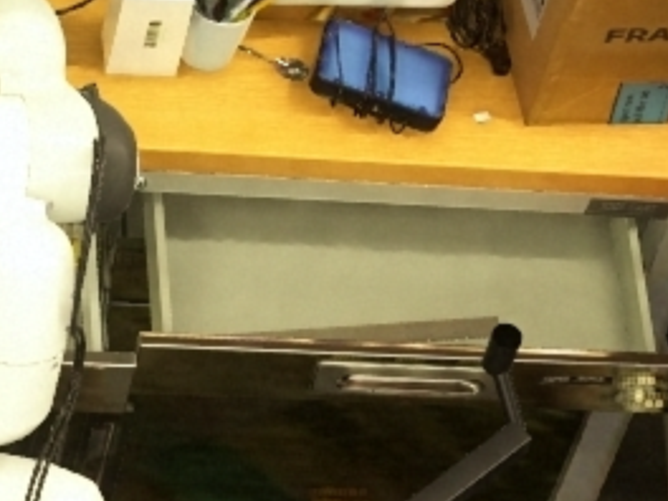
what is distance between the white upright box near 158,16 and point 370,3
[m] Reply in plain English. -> I'd say 0.24 meters.
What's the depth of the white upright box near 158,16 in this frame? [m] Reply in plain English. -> About 4.49 meters from the camera.
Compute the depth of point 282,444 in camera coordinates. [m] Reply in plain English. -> I'd say 4.97 meters.
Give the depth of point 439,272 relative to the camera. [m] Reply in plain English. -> 4.69 meters from the camera.
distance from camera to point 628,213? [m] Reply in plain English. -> That's 4.67 meters.
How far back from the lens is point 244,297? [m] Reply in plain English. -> It's about 4.62 meters away.
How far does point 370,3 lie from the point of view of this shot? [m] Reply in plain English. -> Its depth is about 4.61 meters.
